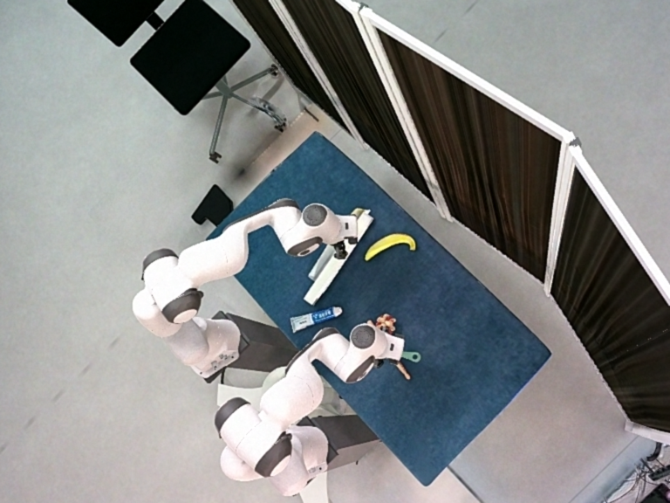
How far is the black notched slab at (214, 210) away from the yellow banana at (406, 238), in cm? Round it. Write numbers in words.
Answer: one hundred thirty-five centimetres
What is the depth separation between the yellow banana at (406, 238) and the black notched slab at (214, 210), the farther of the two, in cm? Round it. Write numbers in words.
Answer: one hundred four centimetres
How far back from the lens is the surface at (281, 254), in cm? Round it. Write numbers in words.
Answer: two hundred forty-nine centimetres
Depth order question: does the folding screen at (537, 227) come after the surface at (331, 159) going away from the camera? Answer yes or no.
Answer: no
